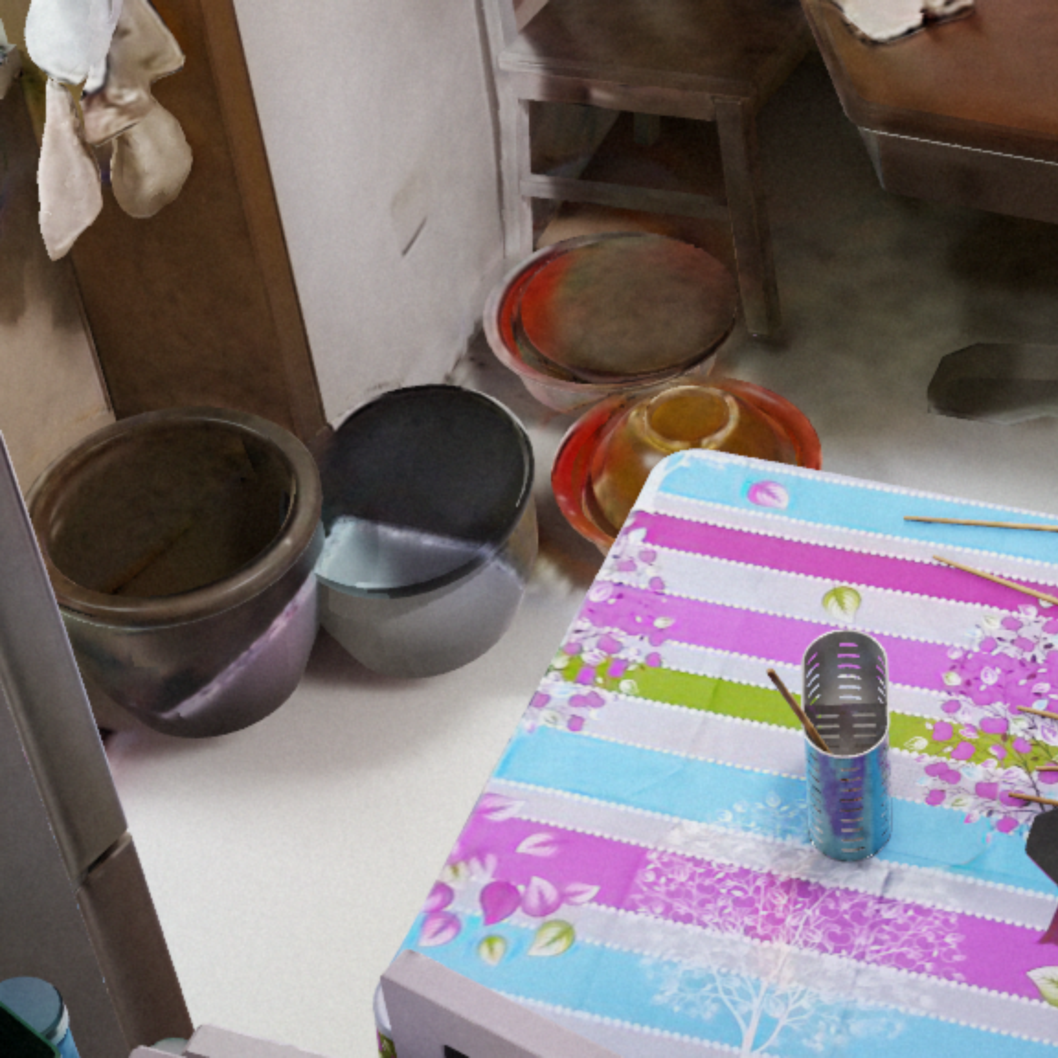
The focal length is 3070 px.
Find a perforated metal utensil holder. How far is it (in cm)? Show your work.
Position in the image: (853, 748)
Edge pixels: (843, 630), (849, 862)
Size in the image = sqrt((849 - 843)^2 + (862 - 630)^2) = 232 px
True size: about 20.4 cm
Depth = focal length * true size / size in the image = 3070 * 20.4 / 232 = 269.9 cm
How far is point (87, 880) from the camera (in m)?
2.251
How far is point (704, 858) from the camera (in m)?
2.701
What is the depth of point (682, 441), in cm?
391.9
